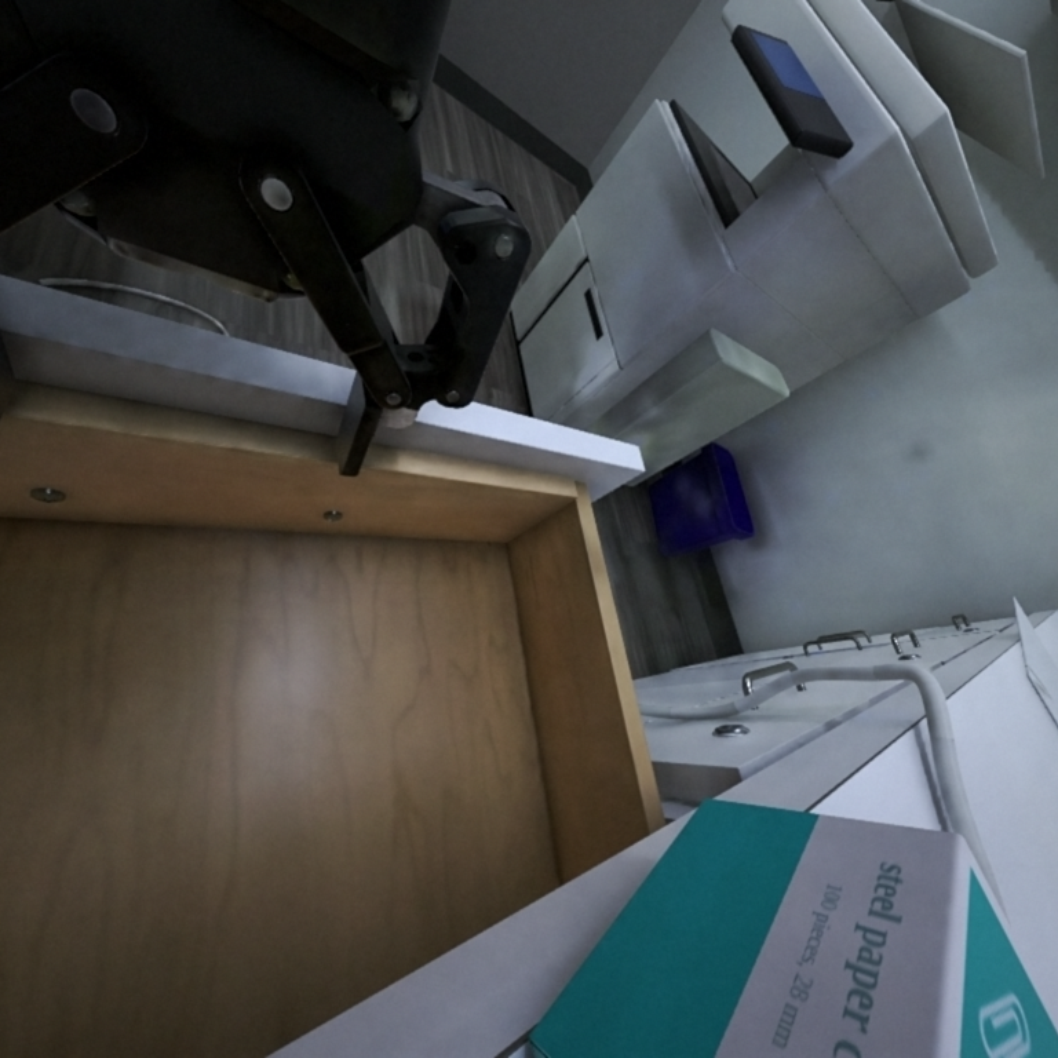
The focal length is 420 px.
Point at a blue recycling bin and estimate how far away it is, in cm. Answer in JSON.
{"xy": [708, 500], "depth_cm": 148.9}
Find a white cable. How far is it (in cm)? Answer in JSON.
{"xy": [970, 831], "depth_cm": 19.7}
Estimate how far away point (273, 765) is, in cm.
19.1
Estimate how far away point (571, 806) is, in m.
0.24
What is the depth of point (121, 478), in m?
0.16
